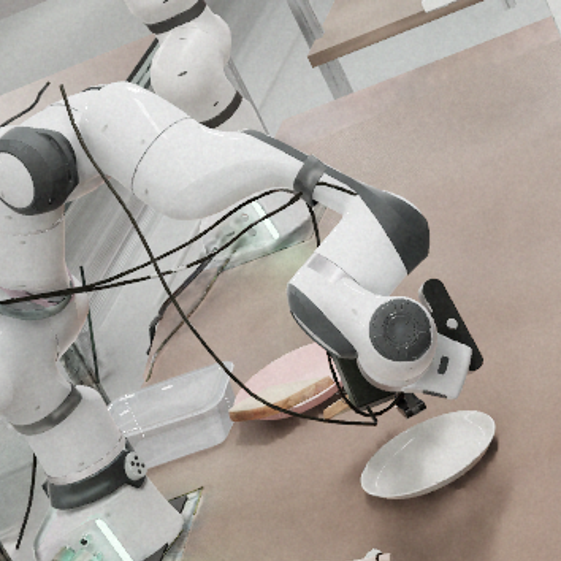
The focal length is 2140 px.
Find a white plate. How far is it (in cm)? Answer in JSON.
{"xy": [442, 455], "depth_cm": 272.0}
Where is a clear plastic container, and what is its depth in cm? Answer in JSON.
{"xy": [168, 404], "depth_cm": 308.8}
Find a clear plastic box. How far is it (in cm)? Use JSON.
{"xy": [208, 433], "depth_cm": 304.4}
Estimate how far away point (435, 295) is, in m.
2.521
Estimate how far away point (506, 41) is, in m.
4.202
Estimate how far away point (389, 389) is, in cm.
246.7
